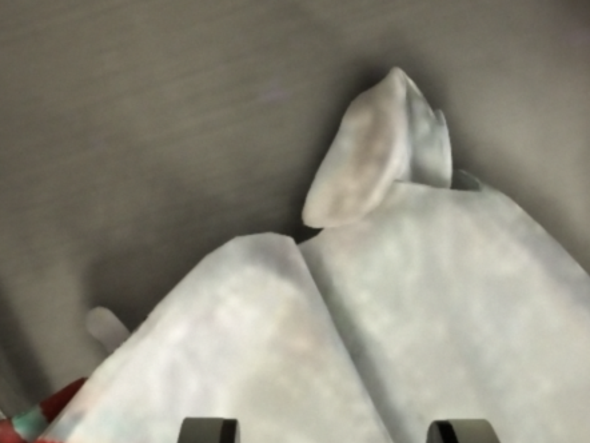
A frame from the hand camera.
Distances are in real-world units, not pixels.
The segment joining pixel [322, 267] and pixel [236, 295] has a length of three centimetres.
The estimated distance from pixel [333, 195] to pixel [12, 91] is nine centimetres.
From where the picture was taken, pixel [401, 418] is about seventeen centimetres away.
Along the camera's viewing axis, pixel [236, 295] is fifteen centimetres out.
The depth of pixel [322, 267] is seventeen centimetres.
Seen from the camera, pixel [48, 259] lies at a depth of seventeen centimetres.
